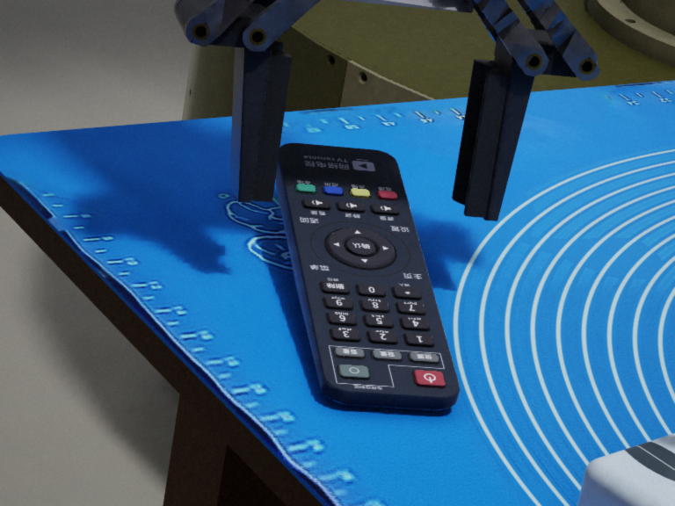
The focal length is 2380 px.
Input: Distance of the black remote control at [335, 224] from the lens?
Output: Around 0.87m.
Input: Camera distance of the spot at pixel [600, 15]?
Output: Around 1.43m.
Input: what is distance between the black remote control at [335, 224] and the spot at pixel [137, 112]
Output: Around 1.26m.
